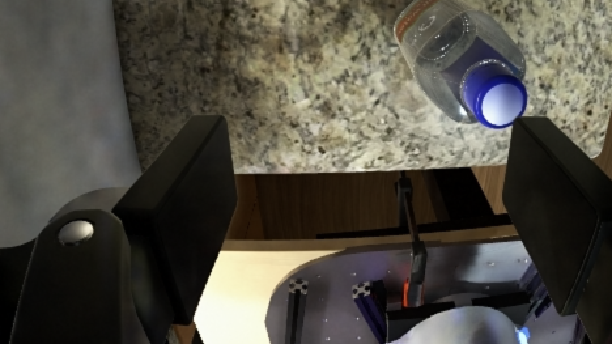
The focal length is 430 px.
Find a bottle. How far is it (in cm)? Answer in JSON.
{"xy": [437, 46], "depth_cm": 24.2}
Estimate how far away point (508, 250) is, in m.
0.443
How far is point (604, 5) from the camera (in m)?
0.361
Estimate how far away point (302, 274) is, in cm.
44.8
